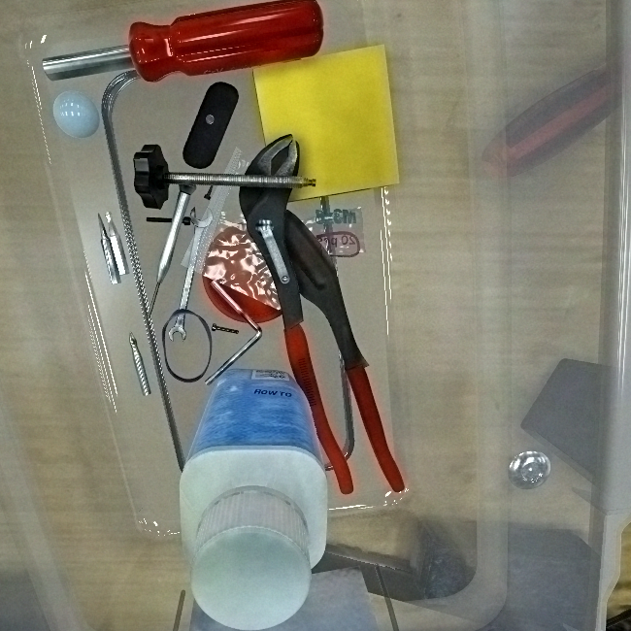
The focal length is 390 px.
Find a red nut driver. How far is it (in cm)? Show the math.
Pixel: (272, 42)
Endpoints: (43, 68), (324, 24)
Size in pixels = √((324 - 43)² + (68 - 24)²) = 284 px
Physical size ≈ 15.4 cm
Depth = focal length × physical size / size in pixels = 390 × 15.4 / 284 = 21.1 cm
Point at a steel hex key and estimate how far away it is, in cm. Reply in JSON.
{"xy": [248, 346], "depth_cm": 25.4}
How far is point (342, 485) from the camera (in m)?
0.271
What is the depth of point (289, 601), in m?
0.127
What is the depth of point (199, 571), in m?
0.124
